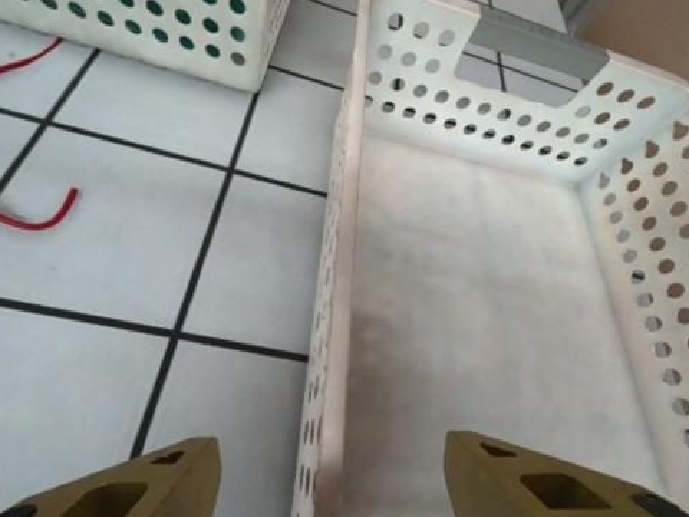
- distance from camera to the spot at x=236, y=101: 0.232 m
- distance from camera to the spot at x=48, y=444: 0.125 m
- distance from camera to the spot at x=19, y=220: 0.159 m
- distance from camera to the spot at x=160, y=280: 0.165 m
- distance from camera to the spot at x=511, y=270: 0.226 m
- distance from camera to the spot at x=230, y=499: 0.134 m
